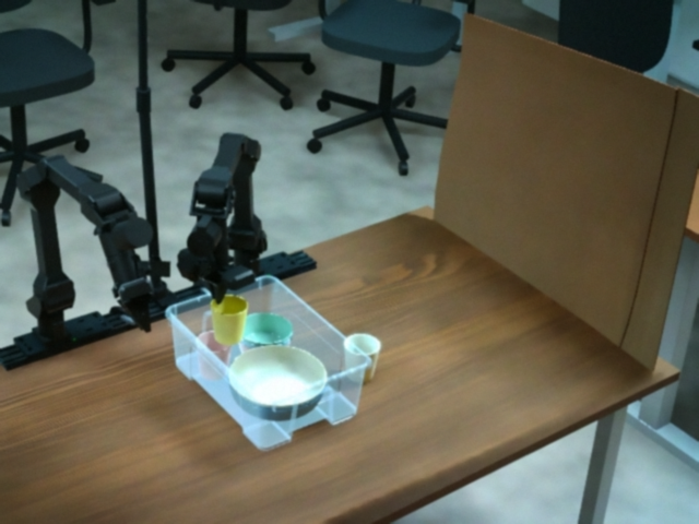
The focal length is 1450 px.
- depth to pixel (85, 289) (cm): 466
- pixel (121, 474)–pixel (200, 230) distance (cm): 49
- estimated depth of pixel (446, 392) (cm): 309
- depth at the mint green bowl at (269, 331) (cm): 318
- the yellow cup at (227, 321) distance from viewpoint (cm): 295
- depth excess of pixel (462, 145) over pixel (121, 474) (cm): 73
